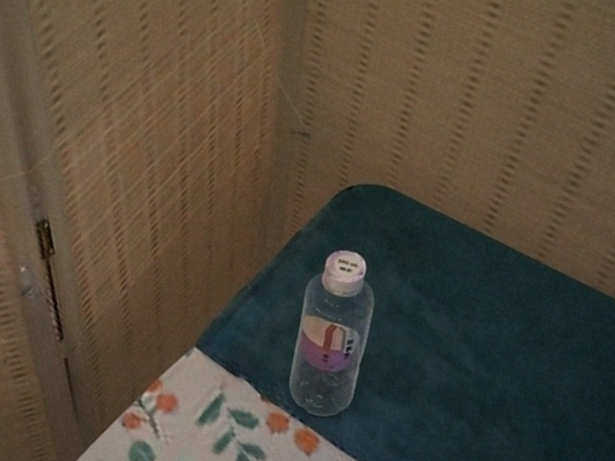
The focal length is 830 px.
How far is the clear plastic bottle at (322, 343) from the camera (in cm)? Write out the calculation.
Real size ≈ 5.4 cm
Opposite edges: (297, 339), (363, 351)
Size in the image = √((363 - 297)² + (351 - 339)²) = 67 px
Depth = focal length × real size / size in the image = 830 × 5.4 / 67 = 66.9 cm
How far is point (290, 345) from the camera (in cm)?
78.9
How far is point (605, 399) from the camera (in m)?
0.752
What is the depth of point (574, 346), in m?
0.792
